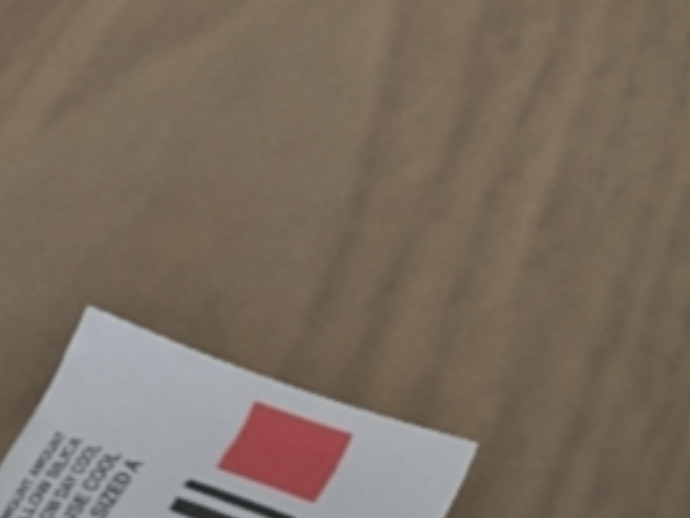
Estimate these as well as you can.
From the camera's point of view, which is nearer: the point at x=675, y=453 or the point at x=345, y=14? Tell me briefly. Answer: Should be the point at x=675, y=453.
From the camera's point of view, which is nearer: the point at x=575, y=302 or the point at x=260, y=482? Tell me briefly. Answer: Should be the point at x=260, y=482.
how far between the point at x=260, y=482 and the point at x=675, y=453
Measure in millimeters. Answer in a sentence. Answer: It's about 38 mm.
Find the depth of the point at x=202, y=368. Measure in millimeters. Tell me briefly. Answer: About 178 mm.
What depth would a depth sensor at the camera report for the point at x=397, y=453, in millimeters? Tell me briefly. Answer: 175 mm, roughly.
Depth to the point at x=506, y=471, please. Measure in millimeters. Tell me briefly. Answer: 182 mm, roughly.
